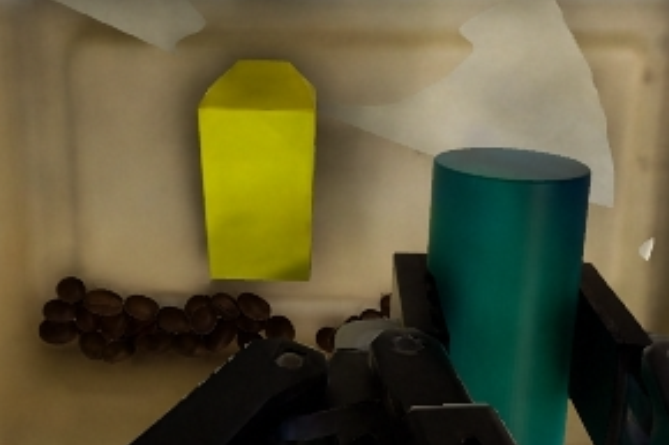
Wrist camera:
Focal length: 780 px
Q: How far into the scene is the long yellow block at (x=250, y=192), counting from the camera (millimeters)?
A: 208 millimeters
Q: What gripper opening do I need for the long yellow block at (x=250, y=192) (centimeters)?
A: 2.9 centimeters
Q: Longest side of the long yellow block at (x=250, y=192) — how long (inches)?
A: 2.5 inches
